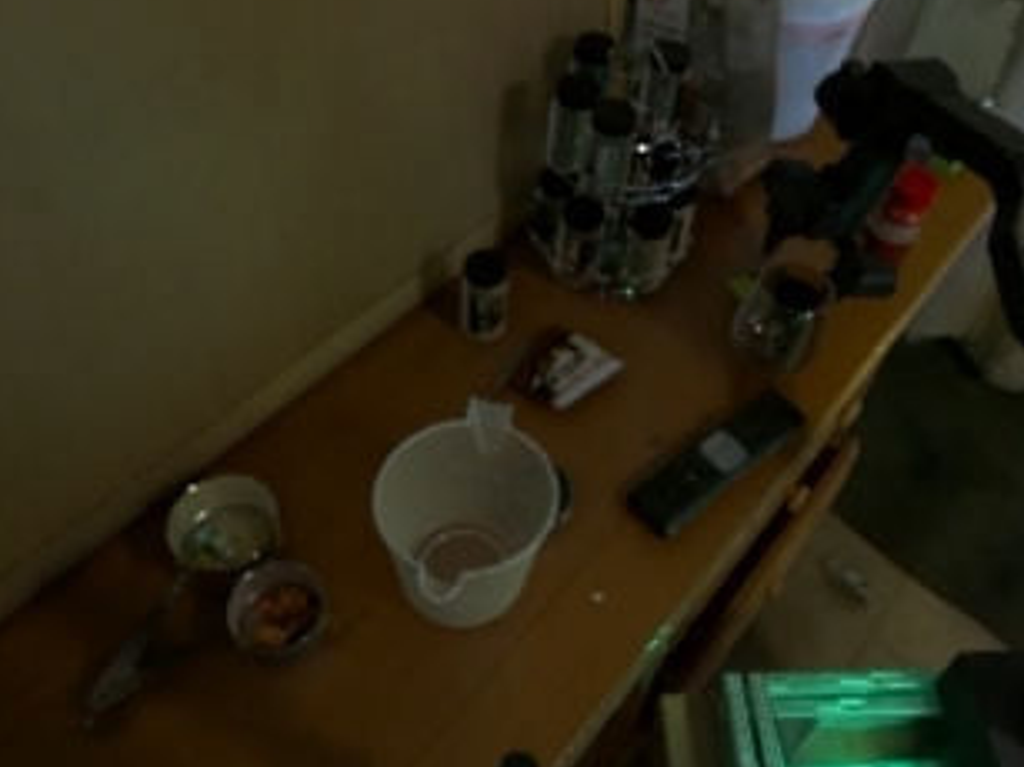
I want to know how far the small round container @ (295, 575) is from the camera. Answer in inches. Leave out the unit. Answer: 31.2
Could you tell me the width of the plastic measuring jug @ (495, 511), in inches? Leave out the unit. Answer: 5.3
